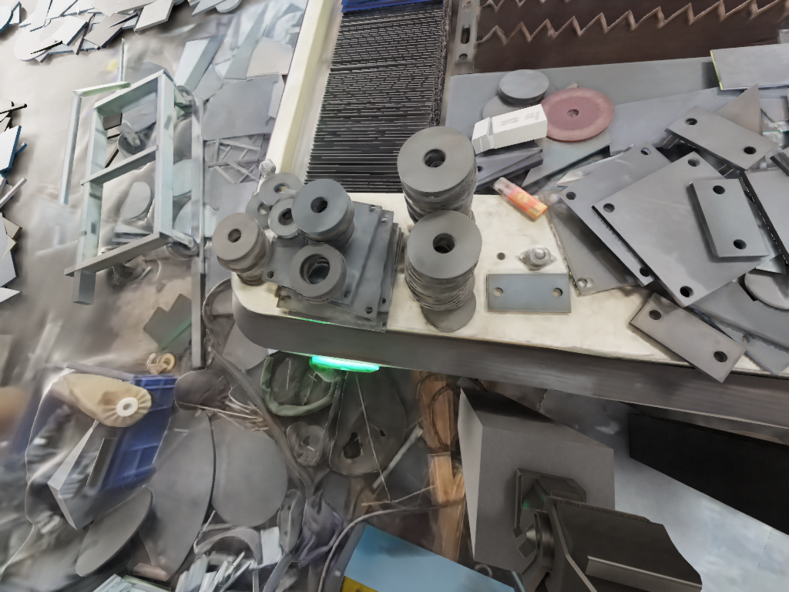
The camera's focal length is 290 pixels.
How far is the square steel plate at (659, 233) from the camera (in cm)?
34.0
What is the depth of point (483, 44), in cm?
52.5
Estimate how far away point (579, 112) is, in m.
0.431
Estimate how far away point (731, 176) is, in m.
0.387
